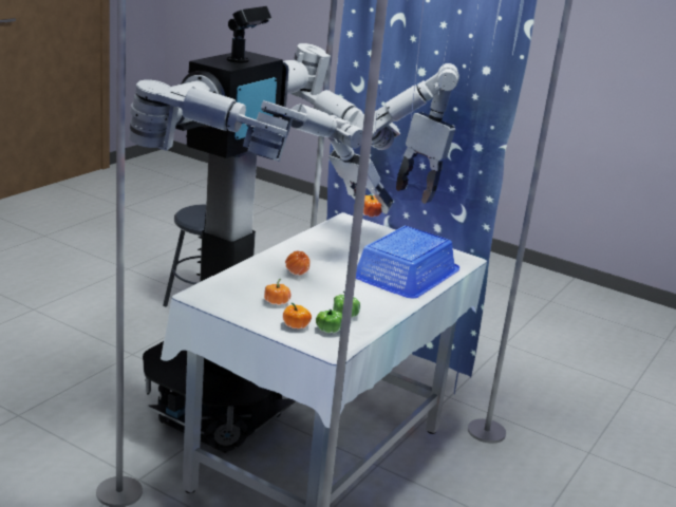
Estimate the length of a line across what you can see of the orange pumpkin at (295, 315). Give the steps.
Actual size ≈ 8.2 cm
Opposite edges: (284, 310), (309, 323)
Size in pixels = √((309 − 284)² + (323 − 310)²) = 28 px
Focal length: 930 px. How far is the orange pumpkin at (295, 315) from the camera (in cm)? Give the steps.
Distance from the camera = focal length × actual size ÷ size in pixels = 930 × 8.2 ÷ 28 = 272.4 cm
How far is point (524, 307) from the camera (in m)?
4.723
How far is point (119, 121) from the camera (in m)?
2.596
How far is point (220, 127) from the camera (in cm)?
265.8
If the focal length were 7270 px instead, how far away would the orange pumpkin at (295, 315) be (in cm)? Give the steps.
Distance from the camera = focal length × actual size ÷ size in pixels = 7270 × 8.2 ÷ 28 = 2129.1 cm
